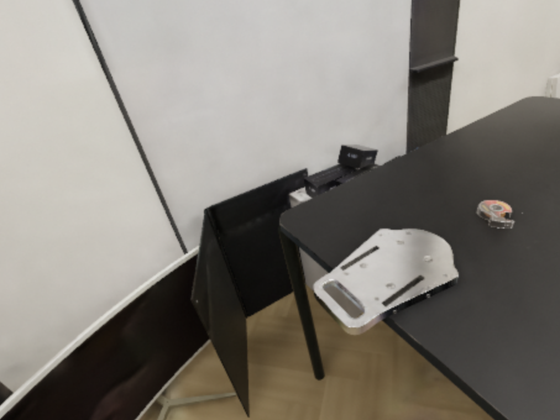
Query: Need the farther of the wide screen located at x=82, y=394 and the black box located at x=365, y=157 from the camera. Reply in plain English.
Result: The black box lies farther out.
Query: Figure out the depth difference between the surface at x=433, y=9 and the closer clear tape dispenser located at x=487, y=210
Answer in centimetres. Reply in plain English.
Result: Around 65.5cm deeper.
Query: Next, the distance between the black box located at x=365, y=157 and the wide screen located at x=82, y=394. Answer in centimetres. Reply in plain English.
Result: 120.9cm or so.
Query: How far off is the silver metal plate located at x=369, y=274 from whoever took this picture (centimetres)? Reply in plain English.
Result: 58.1cm from the camera.
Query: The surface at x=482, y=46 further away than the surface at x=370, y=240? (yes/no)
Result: Yes
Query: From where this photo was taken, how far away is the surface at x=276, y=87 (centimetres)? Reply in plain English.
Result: The surface at x=276, y=87 sits about 116.4cm away.
